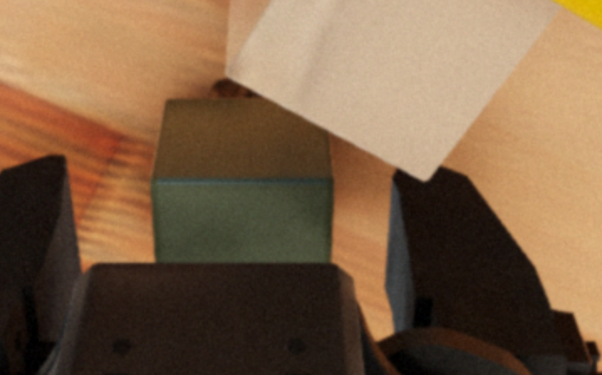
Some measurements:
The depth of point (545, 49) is 19.8 cm.
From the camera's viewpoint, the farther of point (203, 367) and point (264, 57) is point (264, 57).
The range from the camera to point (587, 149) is 20.9 cm.
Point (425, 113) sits 13.7 cm from the camera.
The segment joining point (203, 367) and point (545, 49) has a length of 11.5 cm.
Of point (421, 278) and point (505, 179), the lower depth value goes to point (421, 278).
